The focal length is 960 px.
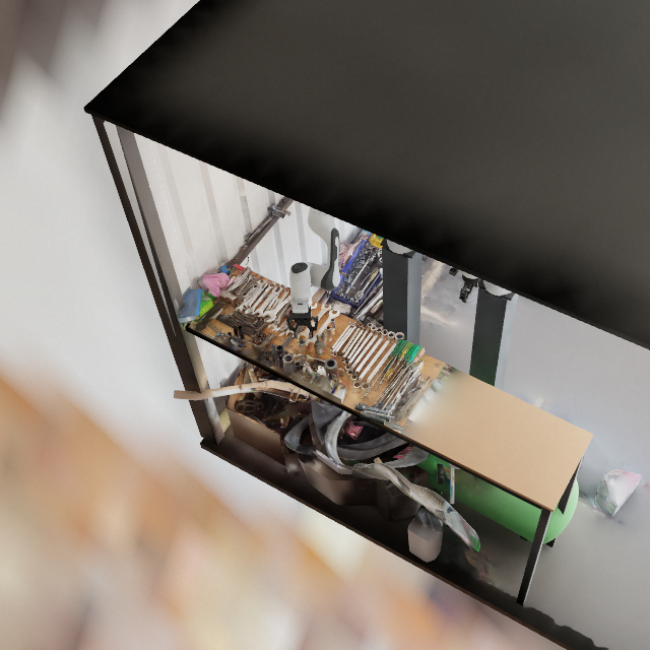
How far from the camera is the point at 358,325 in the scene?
421.9 centimetres

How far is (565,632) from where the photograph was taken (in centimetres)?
443.8

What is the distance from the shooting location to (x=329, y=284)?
396.0 cm

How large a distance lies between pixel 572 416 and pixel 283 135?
2.694m

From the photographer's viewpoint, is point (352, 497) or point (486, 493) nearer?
point (486, 493)

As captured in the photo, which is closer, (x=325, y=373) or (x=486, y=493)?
(x=325, y=373)

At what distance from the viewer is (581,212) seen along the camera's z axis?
9.323ft

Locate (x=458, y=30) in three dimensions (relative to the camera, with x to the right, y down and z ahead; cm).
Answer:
(47.0, -103.5, 337.4)

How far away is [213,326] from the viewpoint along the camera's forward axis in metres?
4.261

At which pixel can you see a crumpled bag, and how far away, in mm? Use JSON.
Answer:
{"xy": [609, 491], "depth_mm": 4660}

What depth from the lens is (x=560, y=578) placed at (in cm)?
458.9

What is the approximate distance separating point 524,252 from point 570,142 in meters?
0.483

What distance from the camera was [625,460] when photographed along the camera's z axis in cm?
493.0

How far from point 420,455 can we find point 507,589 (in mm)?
778

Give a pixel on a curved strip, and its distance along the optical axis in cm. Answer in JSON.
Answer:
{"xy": [418, 531], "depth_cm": 448.1}

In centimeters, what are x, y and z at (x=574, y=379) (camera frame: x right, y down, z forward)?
(136.3, 29.7, 523.6)

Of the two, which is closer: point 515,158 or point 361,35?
point 515,158

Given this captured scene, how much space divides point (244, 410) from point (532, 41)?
251.7 centimetres

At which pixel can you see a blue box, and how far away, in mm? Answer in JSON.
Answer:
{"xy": [196, 296], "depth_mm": 4255}

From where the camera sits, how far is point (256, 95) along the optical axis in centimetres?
323.9
